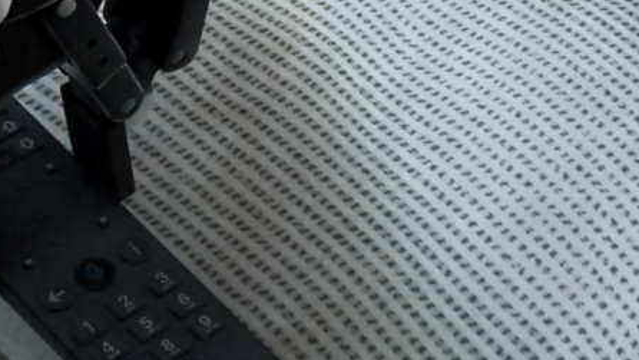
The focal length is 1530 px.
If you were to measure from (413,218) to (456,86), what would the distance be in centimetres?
7.0

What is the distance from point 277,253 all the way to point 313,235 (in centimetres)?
1.4

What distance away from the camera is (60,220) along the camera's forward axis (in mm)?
448

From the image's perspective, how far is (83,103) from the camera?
1.415 feet

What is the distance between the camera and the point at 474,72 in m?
0.57

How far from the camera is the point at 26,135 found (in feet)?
1.53

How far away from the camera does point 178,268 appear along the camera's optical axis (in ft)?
1.45

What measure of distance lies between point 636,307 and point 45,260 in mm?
202

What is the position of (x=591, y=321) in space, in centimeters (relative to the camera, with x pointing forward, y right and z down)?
(50.5, 9.0, 4.7)

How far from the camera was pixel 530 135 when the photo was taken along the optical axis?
0.55 m

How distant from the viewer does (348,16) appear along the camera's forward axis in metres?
0.58

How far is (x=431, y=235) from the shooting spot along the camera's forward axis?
1.683 feet

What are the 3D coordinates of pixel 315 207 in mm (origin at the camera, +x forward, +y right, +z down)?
(511, -1, 9)

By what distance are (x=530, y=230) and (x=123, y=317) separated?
15.9 centimetres
